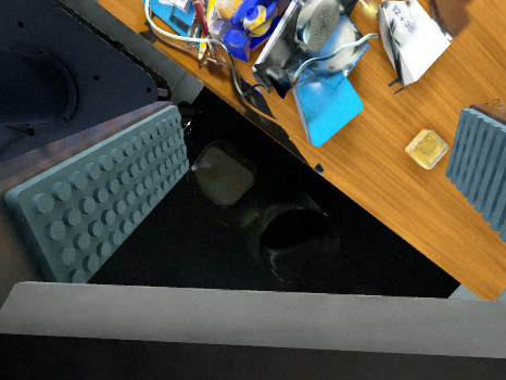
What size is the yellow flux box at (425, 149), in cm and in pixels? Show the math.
True span ≈ 5.9 cm
Edge pixels: (415, 161), (438, 135)
Span in the image = √((438 − 415)² + (161 − 135)²) = 35 px
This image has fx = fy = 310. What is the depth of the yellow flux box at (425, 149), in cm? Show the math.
Distance from the camera = focal length × true span / span in the image = 310 × 5.9 / 35 = 52.3 cm
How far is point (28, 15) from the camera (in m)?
0.719
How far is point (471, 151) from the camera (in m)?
0.087
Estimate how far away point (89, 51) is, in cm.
75.1
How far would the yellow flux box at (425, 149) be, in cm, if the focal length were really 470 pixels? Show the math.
Distance from the camera = focal length × true span / span in the image = 470 × 5.9 / 35 = 79.2 cm
